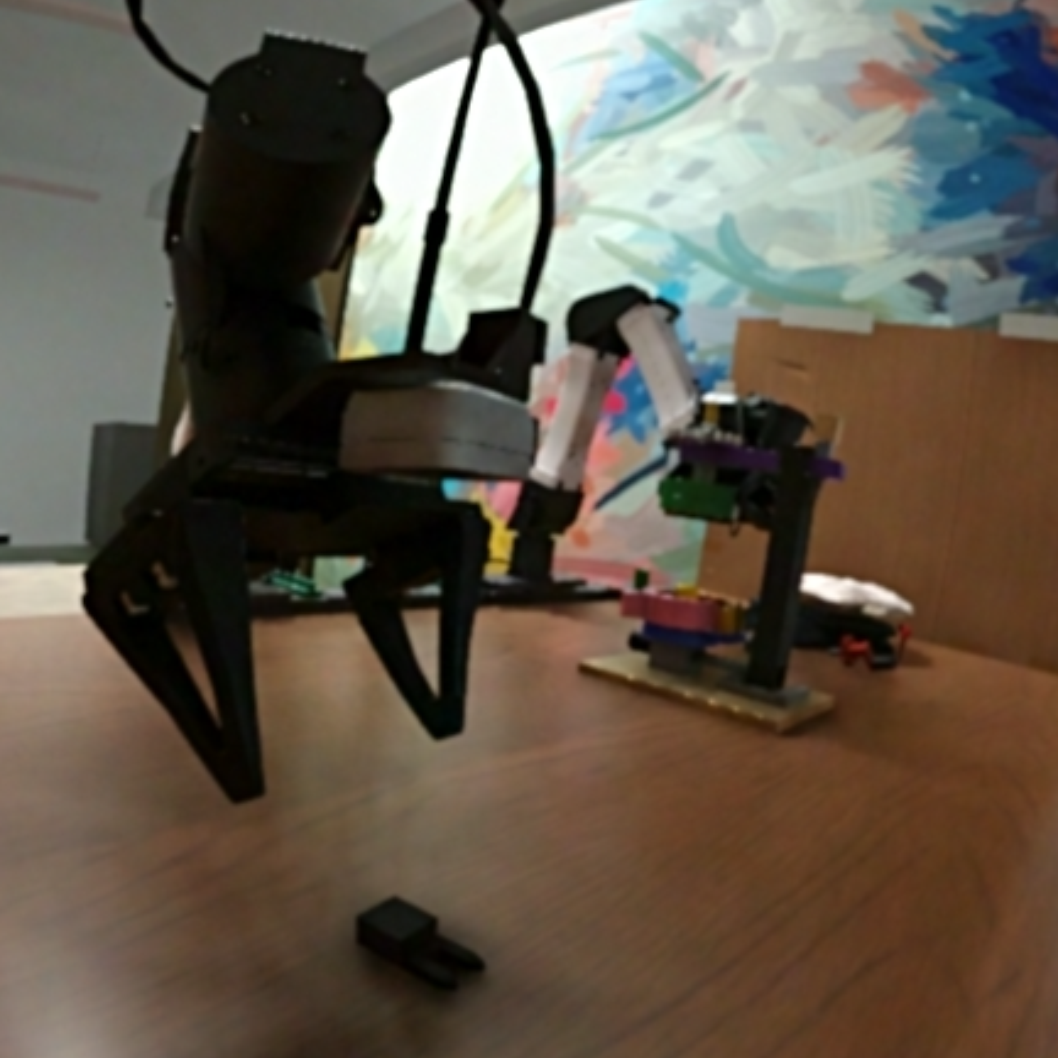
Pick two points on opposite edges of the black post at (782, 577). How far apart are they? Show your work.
True size ≈ 20.8 cm
Endpoints: (764, 690), (803, 446)
Size in pixels = √((803 - 764)² + (690 - 446)²) = 247 px
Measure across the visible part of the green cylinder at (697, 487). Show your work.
True size ≈ 6.5 cm
Endpoints: (661, 483), (734, 493)
Size in pixels = √((734 - 661)² + (493 - 483)²) = 74 px
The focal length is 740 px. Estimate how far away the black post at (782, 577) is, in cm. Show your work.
Distance = focal length × true size / size in pixels = 740 × 20.8 / 247 = 62.3 cm
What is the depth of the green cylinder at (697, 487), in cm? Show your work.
Distance = focal length × true size / size in pixels = 740 × 6.5 / 74 = 65.0 cm
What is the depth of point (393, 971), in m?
0.221
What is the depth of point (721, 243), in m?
1.467
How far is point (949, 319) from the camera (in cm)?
118.9
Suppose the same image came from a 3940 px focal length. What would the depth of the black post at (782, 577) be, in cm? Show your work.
Distance = focal length × true size / size in pixels = 3940 × 20.8 / 247 = 331.8 cm
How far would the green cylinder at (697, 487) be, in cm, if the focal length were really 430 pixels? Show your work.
Distance = focal length × true size / size in pixels = 430 × 6.5 / 74 = 37.8 cm
